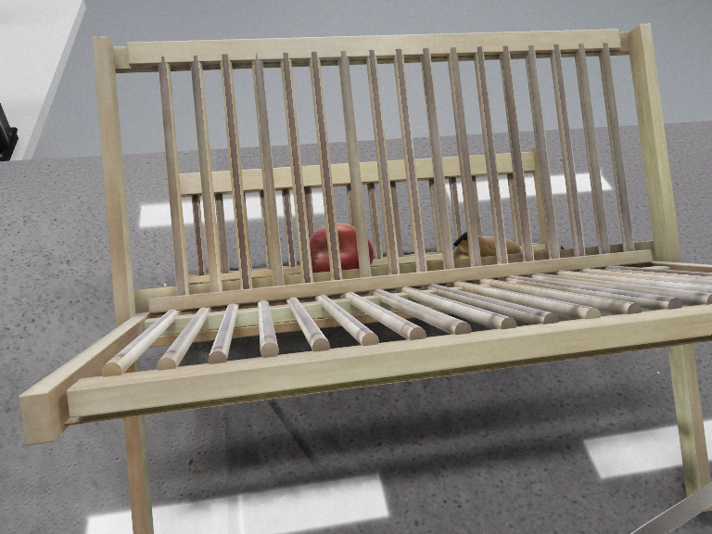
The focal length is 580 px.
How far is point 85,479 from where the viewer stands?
0.465 meters

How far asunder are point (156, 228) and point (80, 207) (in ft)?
0.340

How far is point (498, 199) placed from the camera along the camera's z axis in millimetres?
462

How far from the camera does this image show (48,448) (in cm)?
48.2

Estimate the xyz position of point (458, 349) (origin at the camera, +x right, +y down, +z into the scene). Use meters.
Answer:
(0.043, 0.035, 0.245)

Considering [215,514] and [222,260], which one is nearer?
[215,514]

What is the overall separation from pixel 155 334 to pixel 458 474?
292 millimetres

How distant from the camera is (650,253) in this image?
47.6 cm

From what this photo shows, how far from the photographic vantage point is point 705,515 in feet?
1.549

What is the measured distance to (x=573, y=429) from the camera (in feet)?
1.712

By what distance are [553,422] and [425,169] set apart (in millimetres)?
278

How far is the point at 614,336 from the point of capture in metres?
0.257

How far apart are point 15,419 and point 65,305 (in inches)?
5.12

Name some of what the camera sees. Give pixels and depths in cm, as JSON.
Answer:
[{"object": "dish rack", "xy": [103, 385], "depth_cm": 22.1}]

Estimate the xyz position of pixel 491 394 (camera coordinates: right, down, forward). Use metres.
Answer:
(0.127, 0.119, 0.543)

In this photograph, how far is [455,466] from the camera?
49.0 centimetres

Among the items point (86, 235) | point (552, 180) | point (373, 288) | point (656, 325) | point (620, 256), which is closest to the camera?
point (656, 325)

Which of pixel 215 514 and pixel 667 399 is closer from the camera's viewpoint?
pixel 215 514
